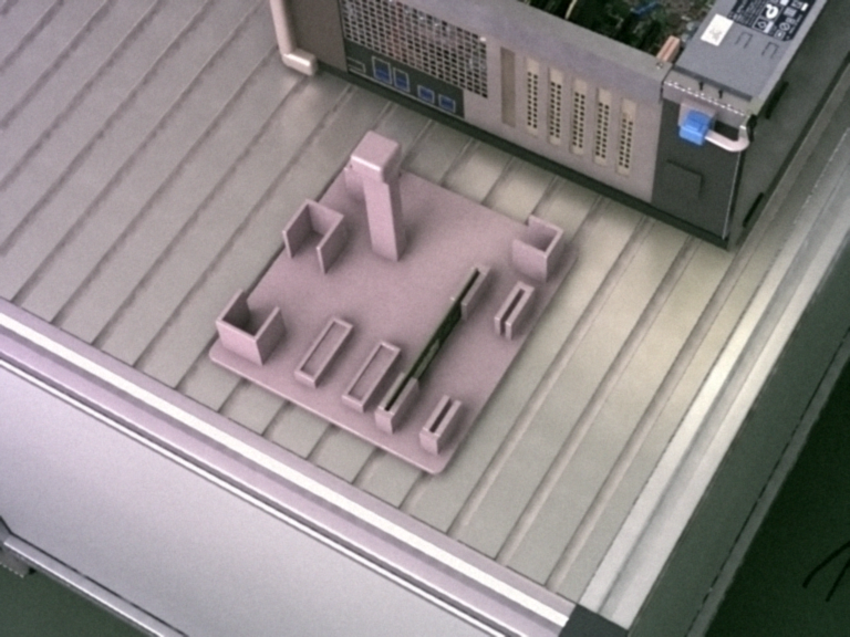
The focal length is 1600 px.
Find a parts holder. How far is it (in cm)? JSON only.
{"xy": [300, 330], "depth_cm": 123.7}
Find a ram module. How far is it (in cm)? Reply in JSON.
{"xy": [444, 329], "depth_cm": 120.6}
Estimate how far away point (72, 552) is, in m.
1.806
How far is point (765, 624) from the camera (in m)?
1.948
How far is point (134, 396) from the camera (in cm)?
123.5
